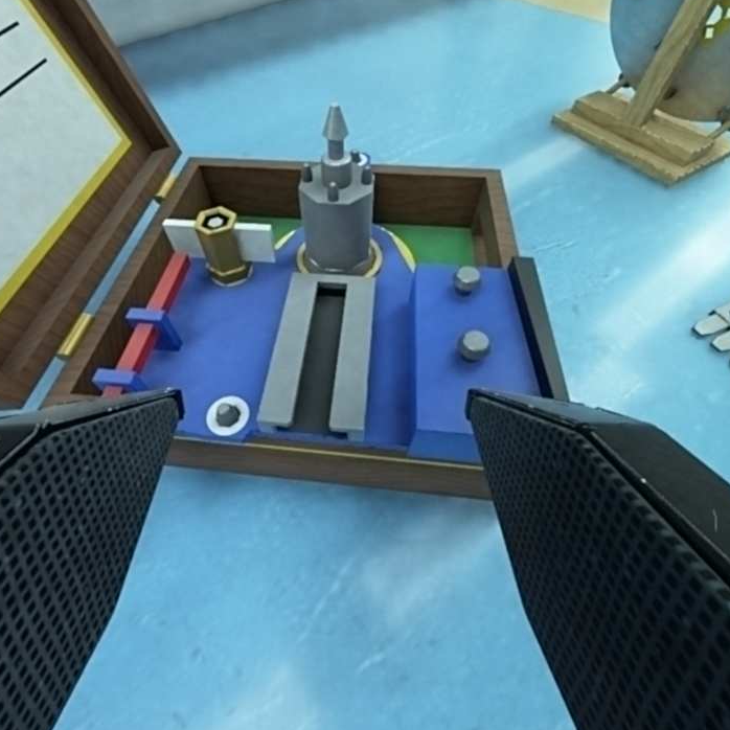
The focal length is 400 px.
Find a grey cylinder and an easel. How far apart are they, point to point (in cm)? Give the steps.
Grey cylinder: pixel (325, 231), depth ≈ 13.4 cm
Easel: pixel (699, 146), depth ≈ 25.4 cm
Offset in the image plane ≈ 24.9 cm
Depth offset = 25.4 − 13.4 = 12.0 cm
Distance = √(offset in the image plane² + depth offset²) = √(24.9² + 12.0²) = 27.6 cm
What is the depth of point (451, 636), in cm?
12.6
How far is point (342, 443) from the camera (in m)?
0.118
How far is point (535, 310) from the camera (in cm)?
11.0
